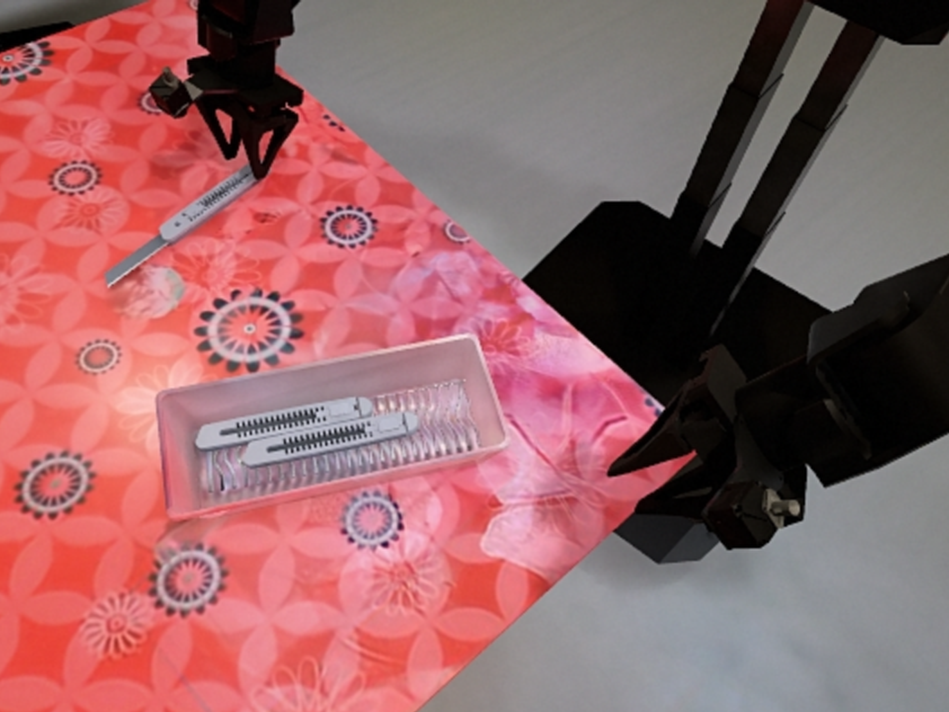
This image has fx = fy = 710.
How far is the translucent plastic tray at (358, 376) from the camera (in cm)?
58.9
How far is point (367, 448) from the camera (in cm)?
63.3
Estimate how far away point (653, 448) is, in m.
0.435
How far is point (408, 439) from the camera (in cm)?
64.6
